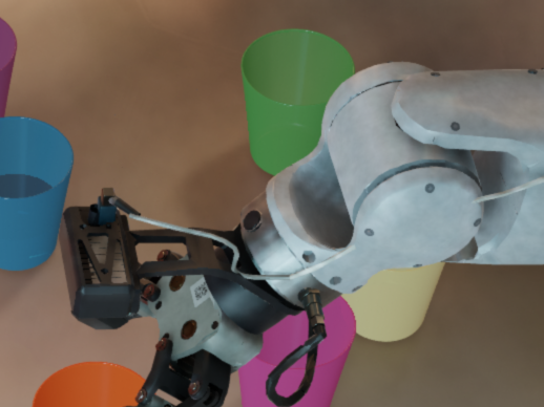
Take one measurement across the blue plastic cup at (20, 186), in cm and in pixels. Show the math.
Real size ~ 10.4 cm
Opposite edges: (4, 116), (39, 265)
Size in the image = sqrt((39 - 4)**2 + (265 - 116)**2) = 153 px
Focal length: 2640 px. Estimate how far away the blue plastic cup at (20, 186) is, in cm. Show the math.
Depth = focal length * real size / size in the image = 2640 * 10.4 / 153 = 179.5 cm
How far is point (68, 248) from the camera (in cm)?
149.4
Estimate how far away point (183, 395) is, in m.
1.559
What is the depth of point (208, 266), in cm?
149.8
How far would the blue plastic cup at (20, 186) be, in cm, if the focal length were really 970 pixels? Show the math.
Depth = focal length * real size / size in the image = 970 * 10.4 / 153 = 65.9 cm
